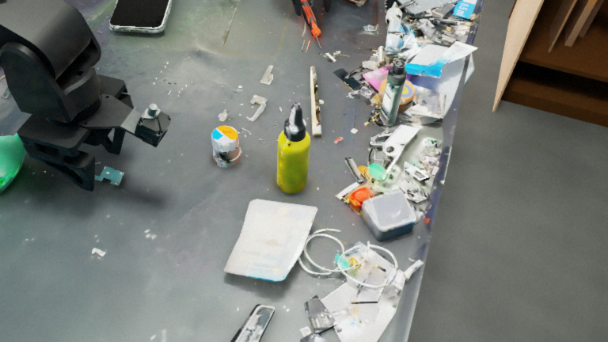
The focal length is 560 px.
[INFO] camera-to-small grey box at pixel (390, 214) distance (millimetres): 618
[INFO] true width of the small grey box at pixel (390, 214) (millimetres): 54
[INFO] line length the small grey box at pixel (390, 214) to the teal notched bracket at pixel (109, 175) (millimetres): 326
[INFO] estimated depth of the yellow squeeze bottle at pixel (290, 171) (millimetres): 624
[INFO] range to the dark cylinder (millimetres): 667
